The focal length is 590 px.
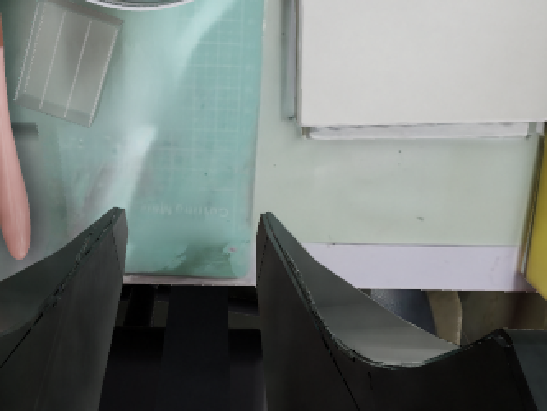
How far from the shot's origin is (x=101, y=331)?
0.124m

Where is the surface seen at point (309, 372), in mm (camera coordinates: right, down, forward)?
(5, 24, 90)

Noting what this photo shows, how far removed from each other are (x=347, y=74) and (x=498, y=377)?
23.7 centimetres

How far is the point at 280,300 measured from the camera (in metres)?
0.115

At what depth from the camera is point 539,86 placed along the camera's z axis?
10.78 inches

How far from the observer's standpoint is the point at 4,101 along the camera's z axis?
26.5 centimetres

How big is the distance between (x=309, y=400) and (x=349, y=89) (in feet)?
0.644

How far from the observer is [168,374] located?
1.473ft

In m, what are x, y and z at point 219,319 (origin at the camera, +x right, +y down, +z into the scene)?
(-0.048, 0.095, 0.508)

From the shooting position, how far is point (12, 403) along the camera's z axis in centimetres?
7.3

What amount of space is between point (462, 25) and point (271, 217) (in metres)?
0.163

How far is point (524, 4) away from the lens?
0.839ft

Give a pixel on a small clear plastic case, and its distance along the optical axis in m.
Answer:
(79, 48), 0.252 m

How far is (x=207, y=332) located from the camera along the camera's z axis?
19.38 inches
